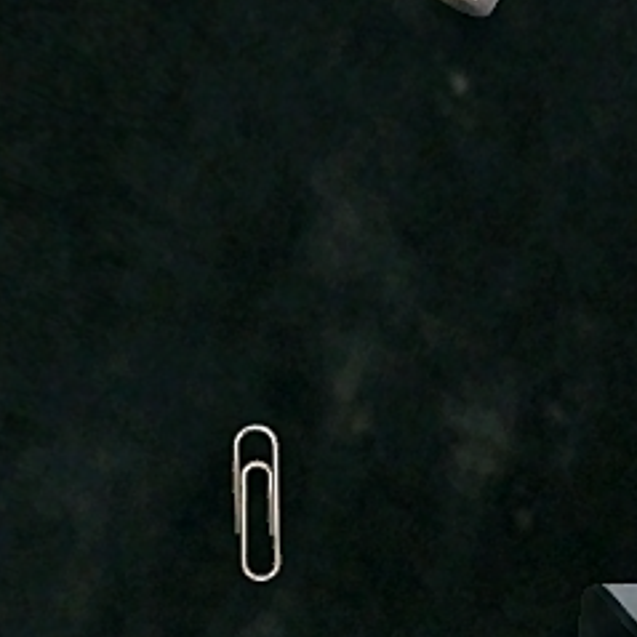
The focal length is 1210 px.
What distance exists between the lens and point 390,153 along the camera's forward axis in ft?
0.69

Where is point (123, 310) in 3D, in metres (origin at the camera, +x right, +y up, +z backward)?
(-0.034, 0.001, -0.209)

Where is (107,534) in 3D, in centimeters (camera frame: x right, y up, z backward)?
(-3.8, -3.9, -21.4)

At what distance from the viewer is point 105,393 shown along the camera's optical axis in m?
0.21

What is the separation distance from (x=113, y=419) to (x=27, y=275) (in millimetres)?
29

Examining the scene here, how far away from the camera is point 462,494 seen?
22.0cm

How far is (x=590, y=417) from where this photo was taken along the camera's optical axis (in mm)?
220

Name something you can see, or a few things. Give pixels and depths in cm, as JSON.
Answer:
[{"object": "paper clip", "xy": [238, 481], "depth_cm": 21.2}]

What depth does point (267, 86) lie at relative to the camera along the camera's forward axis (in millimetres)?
207

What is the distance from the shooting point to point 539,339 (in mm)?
217

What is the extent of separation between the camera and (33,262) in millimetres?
207

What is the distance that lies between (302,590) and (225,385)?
0.04m

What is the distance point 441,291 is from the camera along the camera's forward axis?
0.21 metres

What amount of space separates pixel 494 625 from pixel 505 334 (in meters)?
0.06

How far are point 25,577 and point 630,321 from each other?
117 mm
